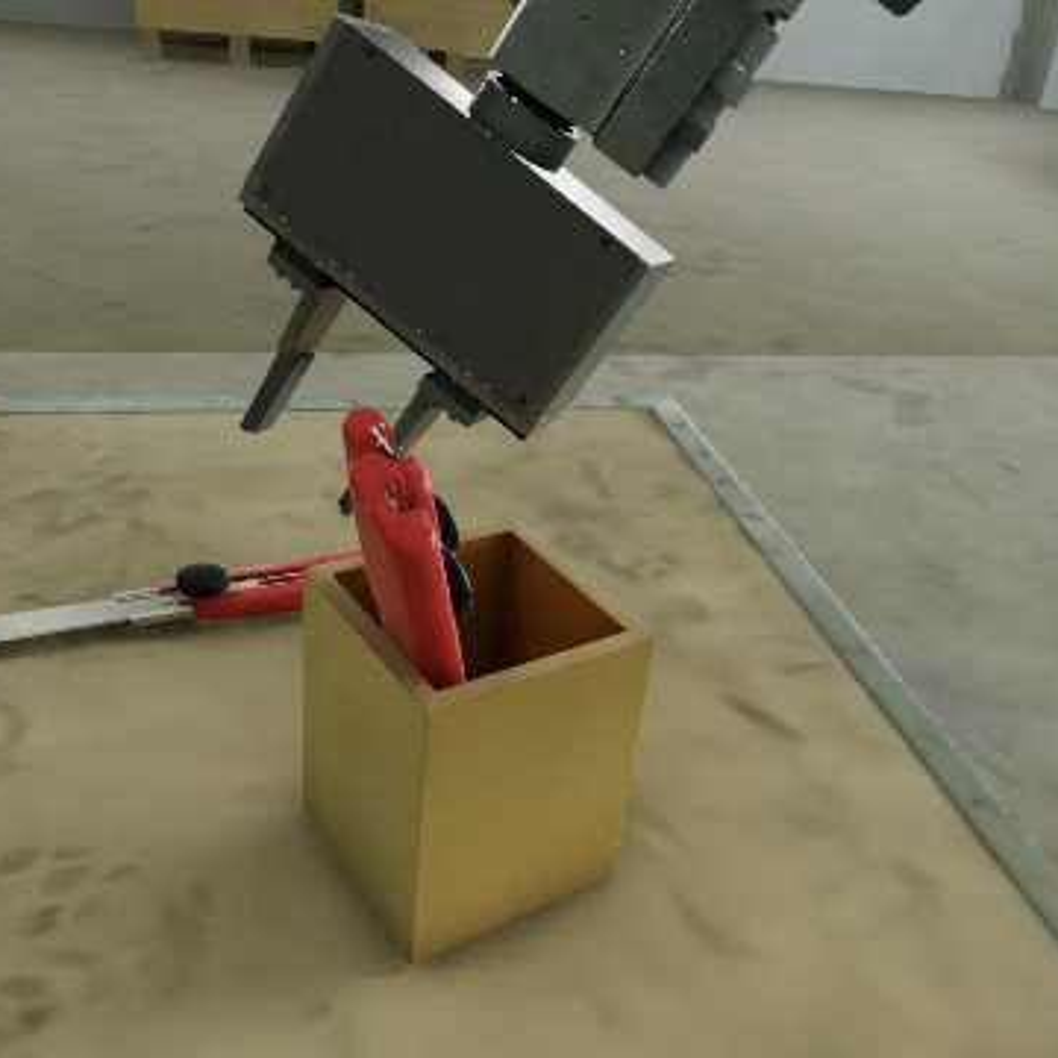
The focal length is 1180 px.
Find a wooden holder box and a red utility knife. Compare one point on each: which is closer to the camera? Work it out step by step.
Wooden holder box: at (545, 686), depth ≈ 33.8 cm
Red utility knife: at (189, 592), depth ≈ 49.4 cm
Compare the depths: 33.8 < 49.4
Closer: wooden holder box
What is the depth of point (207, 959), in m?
0.36
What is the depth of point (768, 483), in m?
2.36
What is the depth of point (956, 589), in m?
2.07
